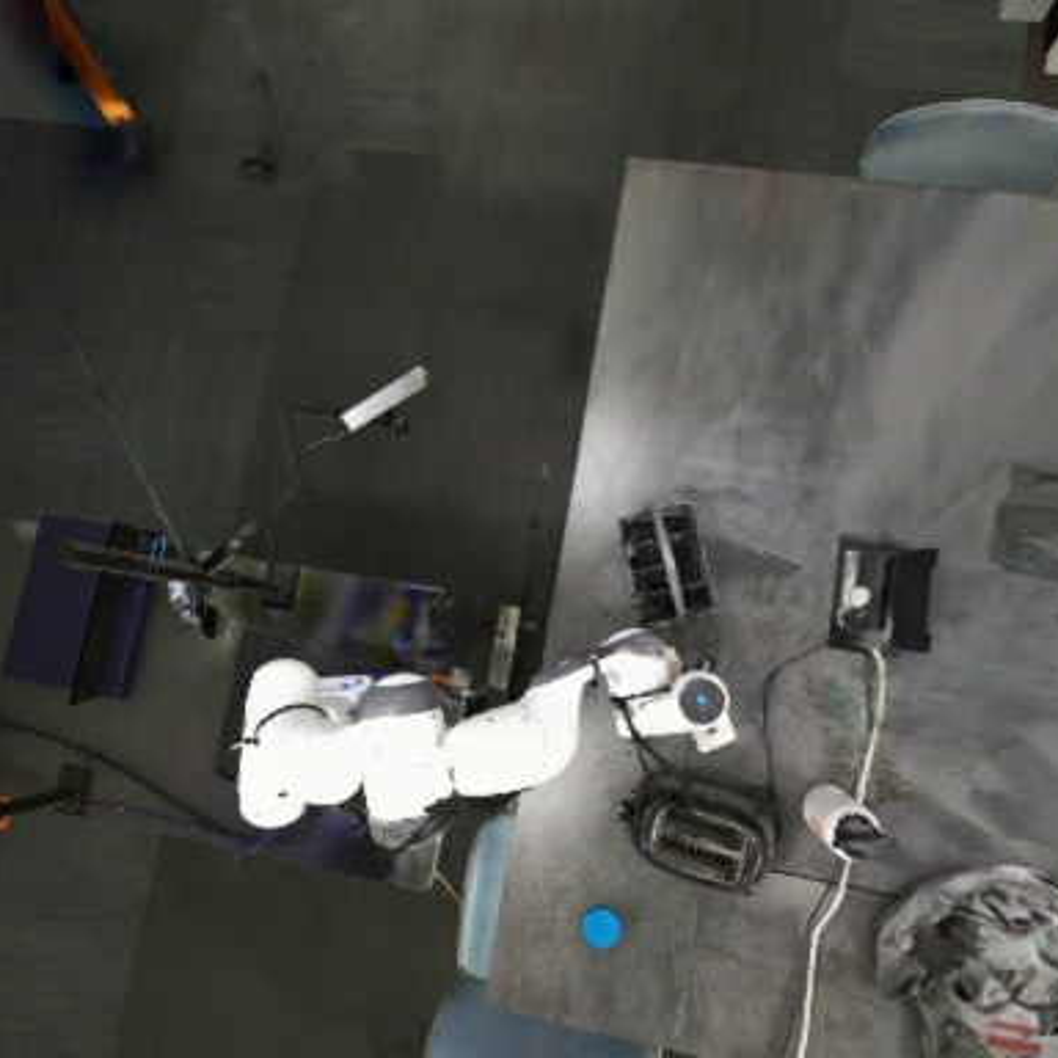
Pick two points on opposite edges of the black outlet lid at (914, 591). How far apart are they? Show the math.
True size ≈ 19.7 cm
Opposite edges: (909, 649), (918, 548)
Size in the image = √((918 - 909)² + (649 - 548)²) = 101 px
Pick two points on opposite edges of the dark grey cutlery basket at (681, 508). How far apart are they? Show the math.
True size ≈ 21.8 cm
Opposite edges: (652, 504), (681, 622)
Size in the image = √((681 - 652)² + (622 - 504)²) = 122 px
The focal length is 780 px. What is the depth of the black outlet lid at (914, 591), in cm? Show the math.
Depth = focal length · true size / size in the image = 780 · 19.7 / 101 = 152.1 cm
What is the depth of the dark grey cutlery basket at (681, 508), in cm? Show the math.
Depth = focal length · true size / size in the image = 780 · 21.8 / 122 = 139.4 cm
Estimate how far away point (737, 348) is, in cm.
165.6
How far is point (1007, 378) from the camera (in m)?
1.584
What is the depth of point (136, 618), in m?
1.637
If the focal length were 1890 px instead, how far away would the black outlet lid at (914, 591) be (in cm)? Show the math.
Depth = focal length · true size / size in the image = 1890 · 19.7 / 101 = 368.6 cm
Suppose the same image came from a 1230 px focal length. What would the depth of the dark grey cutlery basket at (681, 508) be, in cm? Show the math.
Depth = focal length · true size / size in the image = 1230 · 21.8 / 122 = 219.8 cm
